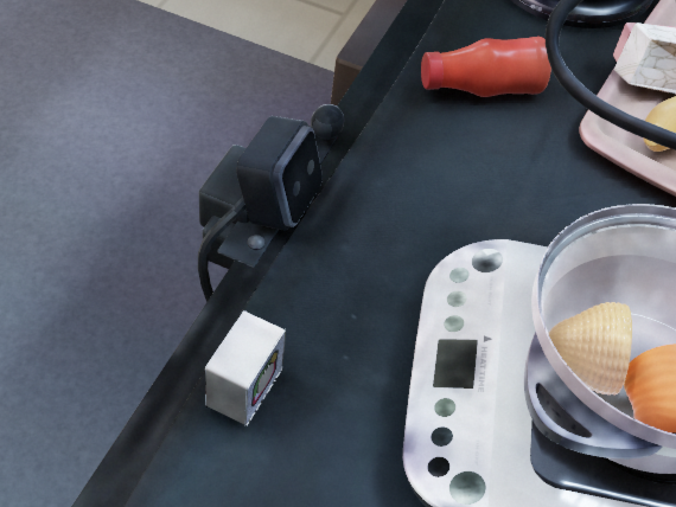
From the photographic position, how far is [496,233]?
21.88 inches

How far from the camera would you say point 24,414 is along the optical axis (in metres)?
1.286

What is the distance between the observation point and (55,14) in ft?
5.839

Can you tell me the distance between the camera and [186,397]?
1.558ft

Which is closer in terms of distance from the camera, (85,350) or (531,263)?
(531,263)

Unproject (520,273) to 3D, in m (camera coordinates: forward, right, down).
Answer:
(0.499, 0.091, 0.010)

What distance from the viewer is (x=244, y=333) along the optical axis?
0.455 m

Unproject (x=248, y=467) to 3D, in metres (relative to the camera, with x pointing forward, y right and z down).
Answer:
(0.455, -0.041, 0.099)

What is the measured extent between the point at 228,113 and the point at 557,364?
1.325 m

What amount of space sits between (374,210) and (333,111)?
0.064m

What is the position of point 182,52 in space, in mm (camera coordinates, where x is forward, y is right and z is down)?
(1747, -277, -357)

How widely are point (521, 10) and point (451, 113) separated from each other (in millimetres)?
119

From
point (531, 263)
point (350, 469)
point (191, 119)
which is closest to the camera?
point (350, 469)

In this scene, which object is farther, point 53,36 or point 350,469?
point 53,36

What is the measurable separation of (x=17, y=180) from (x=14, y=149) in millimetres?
68

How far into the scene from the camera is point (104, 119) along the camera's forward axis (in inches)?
64.17

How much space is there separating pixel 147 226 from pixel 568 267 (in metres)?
1.115

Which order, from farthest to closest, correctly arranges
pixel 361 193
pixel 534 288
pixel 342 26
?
1. pixel 342 26
2. pixel 361 193
3. pixel 534 288

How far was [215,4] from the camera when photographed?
1844 millimetres

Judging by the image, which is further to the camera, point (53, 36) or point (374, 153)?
point (53, 36)

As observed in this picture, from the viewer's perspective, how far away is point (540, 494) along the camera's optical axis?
42.6cm

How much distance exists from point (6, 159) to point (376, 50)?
1067 mm

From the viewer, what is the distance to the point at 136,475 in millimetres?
448
